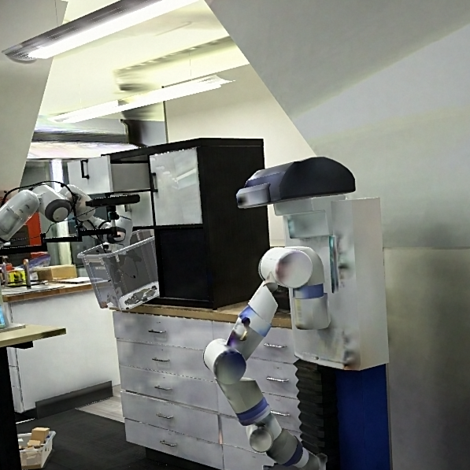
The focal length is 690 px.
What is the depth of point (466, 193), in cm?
220.1
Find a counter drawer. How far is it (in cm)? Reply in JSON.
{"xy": [132, 374], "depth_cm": 359.1}
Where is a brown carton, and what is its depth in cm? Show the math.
Pixel: (52, 275)
Edge pixels: (32, 275), (76, 270)
Size in pixels = √((76 − 32)² + (275 − 270)²) = 44 px
Real size ≈ 35.4 cm
Depth = focal length × real size / size in pixels = 690 × 35.4 / 44 = 555.1 cm
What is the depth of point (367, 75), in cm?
238.6
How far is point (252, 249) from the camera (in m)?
3.270
